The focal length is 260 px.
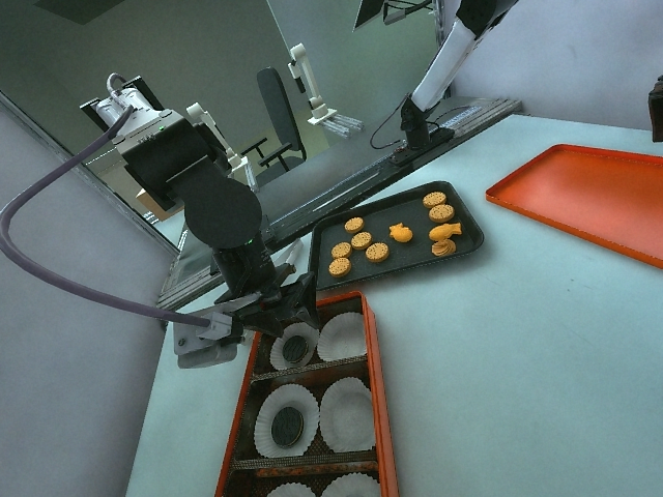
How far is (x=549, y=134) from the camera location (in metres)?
0.594

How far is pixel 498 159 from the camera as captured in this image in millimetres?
602

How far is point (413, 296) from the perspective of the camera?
1.436 ft

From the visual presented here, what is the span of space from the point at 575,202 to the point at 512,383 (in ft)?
1.125

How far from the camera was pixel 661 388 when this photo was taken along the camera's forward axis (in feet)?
0.833

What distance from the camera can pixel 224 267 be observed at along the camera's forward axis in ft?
0.894

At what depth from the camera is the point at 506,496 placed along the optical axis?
0.806 feet

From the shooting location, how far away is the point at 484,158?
24.68 inches

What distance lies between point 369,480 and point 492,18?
692 mm

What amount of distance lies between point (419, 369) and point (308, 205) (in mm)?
590

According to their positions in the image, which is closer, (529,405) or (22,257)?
(22,257)

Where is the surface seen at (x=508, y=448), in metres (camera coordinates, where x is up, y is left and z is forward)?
(-0.209, -0.184, 0.267)

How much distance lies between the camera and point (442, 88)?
591 mm

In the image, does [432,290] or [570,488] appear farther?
[432,290]

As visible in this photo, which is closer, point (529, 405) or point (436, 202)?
point (529, 405)

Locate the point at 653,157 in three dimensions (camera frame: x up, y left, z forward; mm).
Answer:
(151, -535, 427)

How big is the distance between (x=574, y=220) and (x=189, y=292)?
2.915 feet
